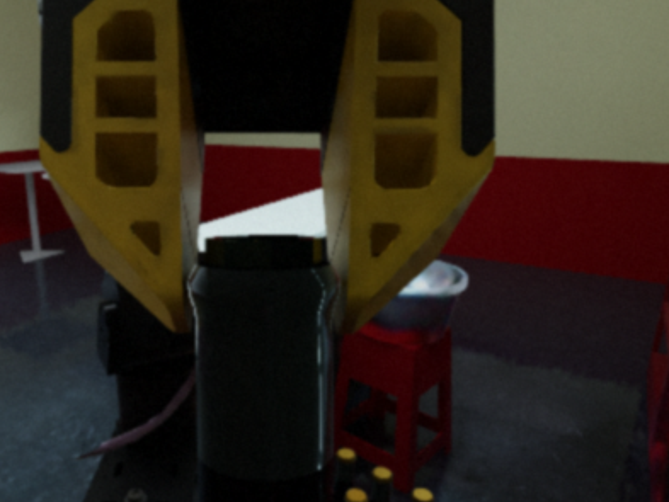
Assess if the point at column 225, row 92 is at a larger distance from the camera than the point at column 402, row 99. Yep.
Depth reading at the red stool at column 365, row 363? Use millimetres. 1776
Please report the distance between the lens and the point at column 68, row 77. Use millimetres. 90
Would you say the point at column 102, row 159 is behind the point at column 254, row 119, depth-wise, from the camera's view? Nope.
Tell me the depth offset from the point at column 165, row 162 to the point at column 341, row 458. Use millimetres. 704
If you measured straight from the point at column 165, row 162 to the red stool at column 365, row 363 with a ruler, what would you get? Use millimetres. 1731
